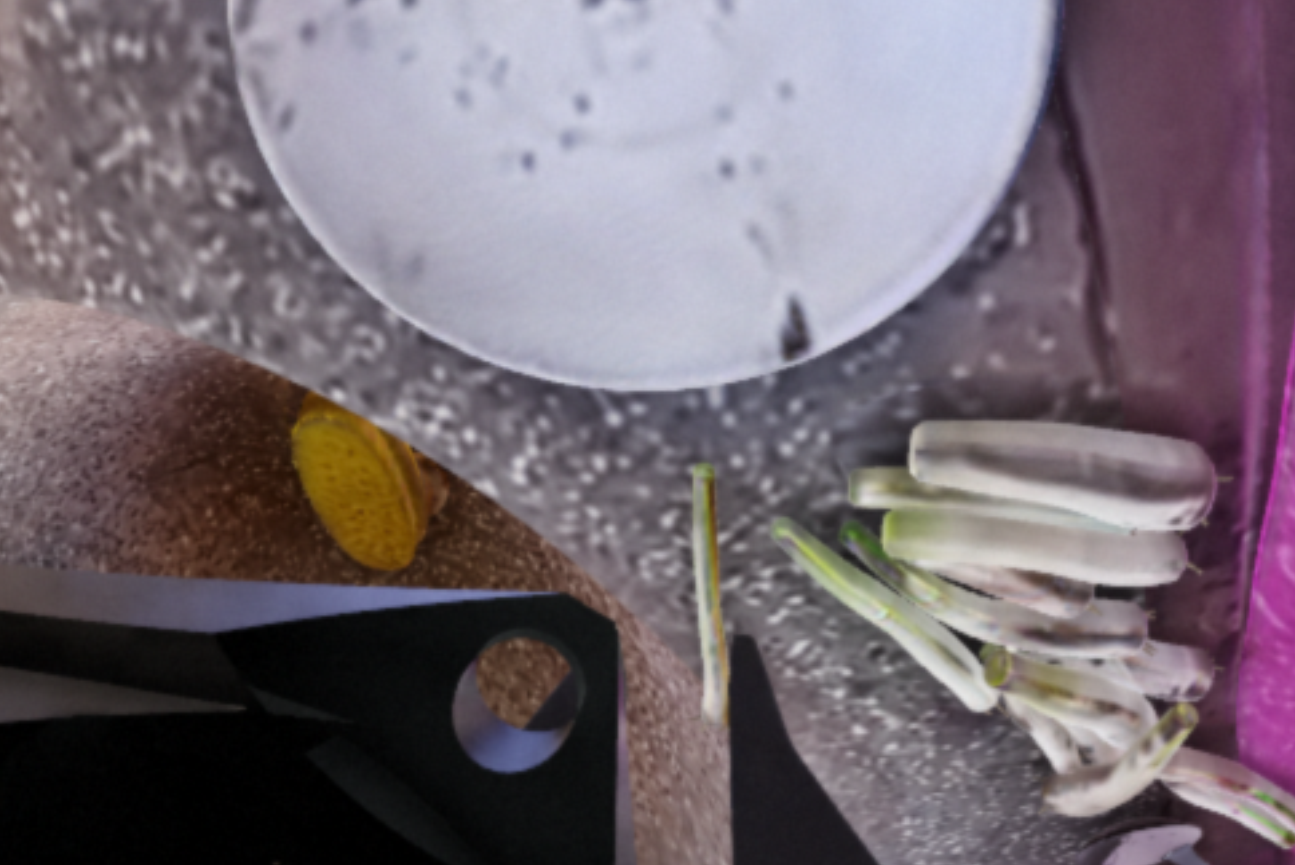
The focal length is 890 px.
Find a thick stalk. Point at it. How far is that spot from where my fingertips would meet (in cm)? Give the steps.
Where the fingertips would meet: pixel (678, 659), depth ≈ 14.3 cm
Thick stalk: pixel (1092, 475), depth ≈ 14.4 cm
Ahead = object depth − fingertip depth = 14.4 − 14.3 = 0.1 cm
Right of the fingertips ≈ 7.0 cm
Down from the fingertips ≈ -3.0 cm
Straight-line distance = √(ahead² + right² + down²) = √(0.1² + 7.0² + (-3.0)²) = 7.6 cm
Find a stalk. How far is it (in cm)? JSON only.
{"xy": [710, 582], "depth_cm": 17.5}
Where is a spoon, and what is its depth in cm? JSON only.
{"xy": [1157, 844], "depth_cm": 26.4}
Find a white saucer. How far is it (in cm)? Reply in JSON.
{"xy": [504, 79], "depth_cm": 11.1}
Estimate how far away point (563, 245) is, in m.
0.125
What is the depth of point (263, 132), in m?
0.101
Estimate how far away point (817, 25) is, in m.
0.106
